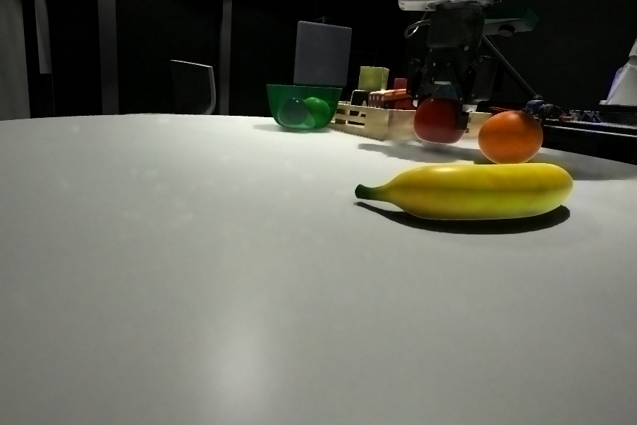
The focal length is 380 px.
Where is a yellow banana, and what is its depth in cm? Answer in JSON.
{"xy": [449, 185], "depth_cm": 24.5}
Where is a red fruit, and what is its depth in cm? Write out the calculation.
Pixel: (441, 129)
Endpoints: (439, 97), (439, 143)
Size in the image = 143 - 97 = 46 px
Physical size ≈ 6.9 cm
Depth = focal length · physical size / size in the image = 380 · 6.9 / 46 = 57.0 cm
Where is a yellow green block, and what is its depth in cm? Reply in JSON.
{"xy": [374, 80], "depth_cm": 86.2}
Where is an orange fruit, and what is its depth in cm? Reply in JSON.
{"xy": [496, 134], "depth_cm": 46.9}
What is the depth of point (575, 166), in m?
0.520
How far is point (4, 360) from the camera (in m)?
0.113
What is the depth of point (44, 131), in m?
0.545
